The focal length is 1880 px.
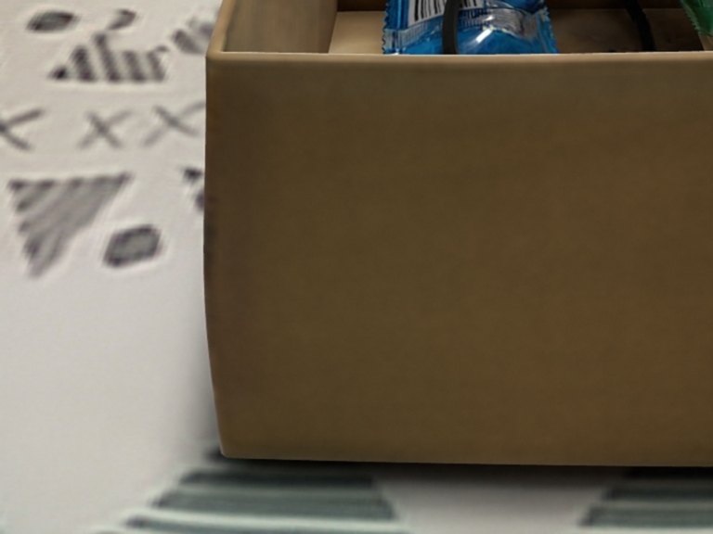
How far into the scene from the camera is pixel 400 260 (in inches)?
12.95

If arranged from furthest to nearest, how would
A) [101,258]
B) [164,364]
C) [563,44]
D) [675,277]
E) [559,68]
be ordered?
1. [563,44]
2. [101,258]
3. [164,364]
4. [675,277]
5. [559,68]

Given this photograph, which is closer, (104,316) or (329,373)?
(329,373)

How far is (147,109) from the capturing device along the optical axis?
1.565 feet

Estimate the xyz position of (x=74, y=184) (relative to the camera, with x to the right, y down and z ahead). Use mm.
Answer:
(-68, -20, 452)

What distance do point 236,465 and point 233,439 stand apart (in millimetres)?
12

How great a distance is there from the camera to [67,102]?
48.4 centimetres

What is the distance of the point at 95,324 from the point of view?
0.40 metres

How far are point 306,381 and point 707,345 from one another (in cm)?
7.3

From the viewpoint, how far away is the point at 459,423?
350mm

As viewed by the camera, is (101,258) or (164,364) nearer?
(164,364)

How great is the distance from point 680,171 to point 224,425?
0.331ft

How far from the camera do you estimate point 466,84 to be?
307 mm

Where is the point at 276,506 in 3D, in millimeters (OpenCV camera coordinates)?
(-15, 45, 356)

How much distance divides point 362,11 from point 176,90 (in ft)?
0.21

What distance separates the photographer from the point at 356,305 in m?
0.34

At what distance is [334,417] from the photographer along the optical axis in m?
0.35
